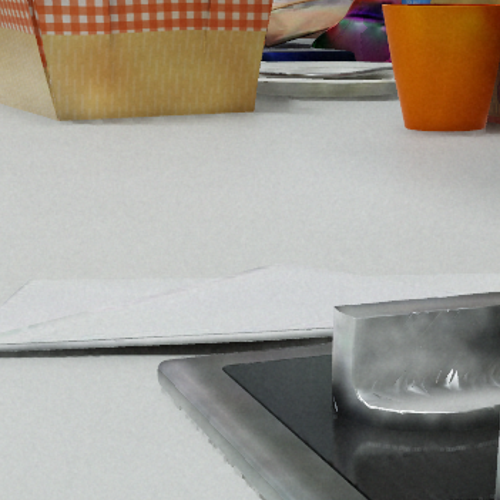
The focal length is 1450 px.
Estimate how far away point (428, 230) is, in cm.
55.0
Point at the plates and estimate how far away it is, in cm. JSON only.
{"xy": [294, 89], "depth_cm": 116.8}
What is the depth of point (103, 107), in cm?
98.3
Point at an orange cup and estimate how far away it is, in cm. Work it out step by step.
Pixel: (455, 91)
Edges: (445, 4), (445, 131)
Size in pixels = 131 - 4 = 127 px
Real size ≈ 7.7 cm
Depth = focal length * real size / size in pixels = 1450 * 7.7 / 127 = 87.9 cm
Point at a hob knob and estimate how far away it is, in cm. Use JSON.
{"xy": [405, 368], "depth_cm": 29.0}
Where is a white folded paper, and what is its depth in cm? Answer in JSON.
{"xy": [194, 315], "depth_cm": 37.8}
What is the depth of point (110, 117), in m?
0.989
